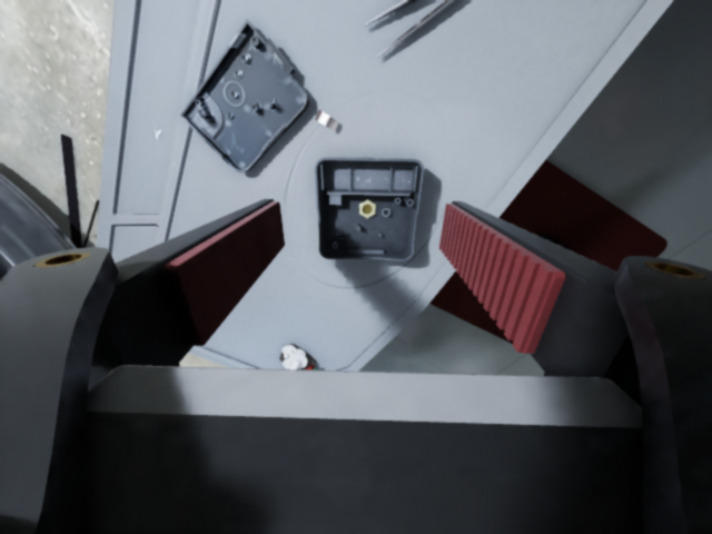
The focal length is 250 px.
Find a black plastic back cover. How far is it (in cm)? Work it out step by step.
Pixel: (264, 107)
Opposite edges: (205, 141), (283, 56)
Size in pixels = √((283 - 205)² + (141 - 56)²) = 115 px
Physical size ≈ 6.0 cm
Distance = focal length × physical size / size in pixels = 250 × 6.0 / 115 = 13.0 cm
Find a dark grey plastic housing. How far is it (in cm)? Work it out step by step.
Pixel: (367, 215)
Opposite edges: (317, 207), (419, 210)
Size in pixels = √((419 - 317)² + (210 - 207)²) = 102 px
Physical size ≈ 5.6 cm
Distance = focal length × physical size / size in pixels = 250 × 5.6 / 102 = 13.7 cm
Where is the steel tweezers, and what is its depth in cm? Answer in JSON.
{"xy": [407, 33], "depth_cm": 11.5}
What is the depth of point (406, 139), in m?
0.137
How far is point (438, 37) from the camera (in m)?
0.118
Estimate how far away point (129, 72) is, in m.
0.128
